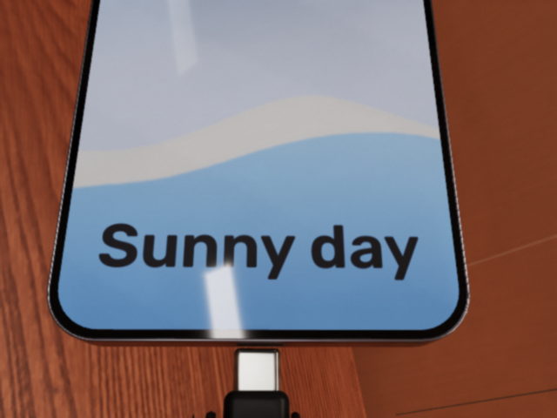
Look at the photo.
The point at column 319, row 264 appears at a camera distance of 10 cm.
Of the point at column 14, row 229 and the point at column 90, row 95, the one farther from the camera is the point at column 14, row 229.
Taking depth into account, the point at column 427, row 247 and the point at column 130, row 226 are 6 cm apart.
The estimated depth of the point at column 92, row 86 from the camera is 11 cm.
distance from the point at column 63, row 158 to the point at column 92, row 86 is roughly 26 cm
